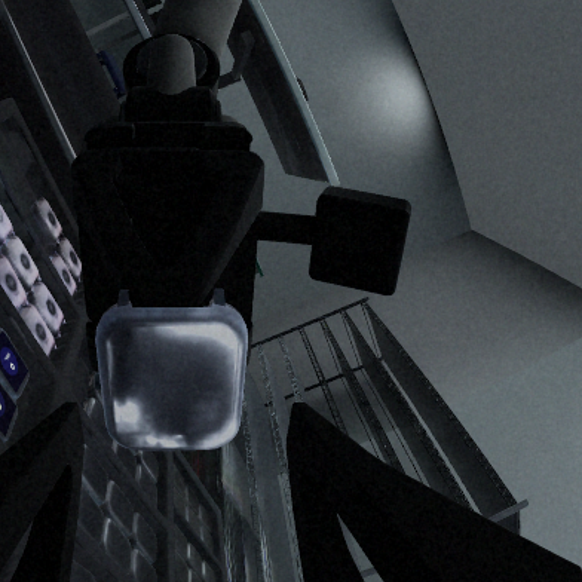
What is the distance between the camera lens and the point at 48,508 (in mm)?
87

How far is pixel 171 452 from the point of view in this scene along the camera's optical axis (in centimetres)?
53.9

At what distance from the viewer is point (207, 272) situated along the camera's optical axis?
0.402 feet

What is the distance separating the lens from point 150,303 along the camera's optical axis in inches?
4.36

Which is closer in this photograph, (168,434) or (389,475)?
(389,475)

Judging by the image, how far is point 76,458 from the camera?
0.098 m

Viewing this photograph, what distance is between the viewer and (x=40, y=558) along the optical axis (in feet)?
0.260

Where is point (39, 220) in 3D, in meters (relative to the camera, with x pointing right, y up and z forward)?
(-0.237, 0.069, 0.426)

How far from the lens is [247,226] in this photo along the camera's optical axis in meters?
0.157

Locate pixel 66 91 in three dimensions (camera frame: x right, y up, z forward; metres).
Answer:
(-0.342, 0.319, 0.680)

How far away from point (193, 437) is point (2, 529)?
75 mm

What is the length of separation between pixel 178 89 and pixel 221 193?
5.62 inches

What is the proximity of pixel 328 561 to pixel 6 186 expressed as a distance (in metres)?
0.381

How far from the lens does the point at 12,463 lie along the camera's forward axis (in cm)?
6.7

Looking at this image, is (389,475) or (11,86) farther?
(11,86)

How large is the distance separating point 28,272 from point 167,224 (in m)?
0.225
